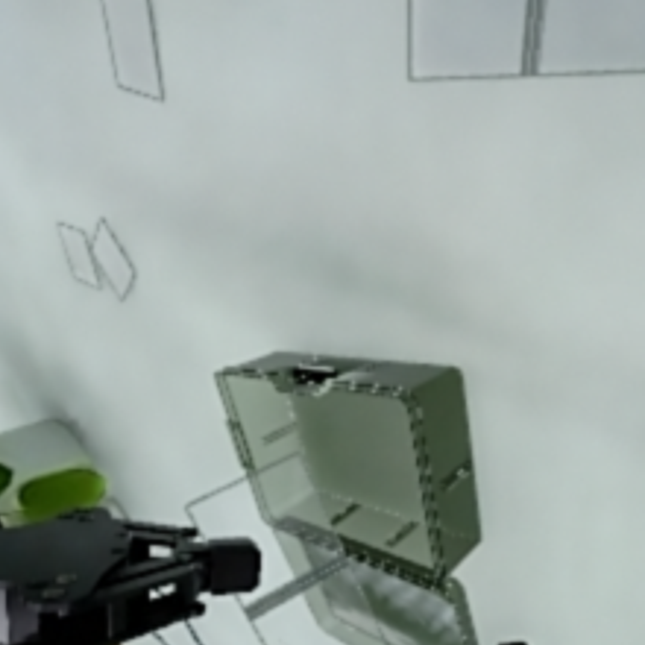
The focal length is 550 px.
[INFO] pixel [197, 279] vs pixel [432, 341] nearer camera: pixel [432, 341]
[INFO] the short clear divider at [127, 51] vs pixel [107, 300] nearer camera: the short clear divider at [127, 51]
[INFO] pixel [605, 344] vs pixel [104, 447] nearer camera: pixel [605, 344]
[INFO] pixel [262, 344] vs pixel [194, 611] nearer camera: pixel [194, 611]
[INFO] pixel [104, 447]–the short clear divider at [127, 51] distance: 47 cm
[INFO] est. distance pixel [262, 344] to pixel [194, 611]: 22 cm
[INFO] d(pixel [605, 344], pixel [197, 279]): 29 cm
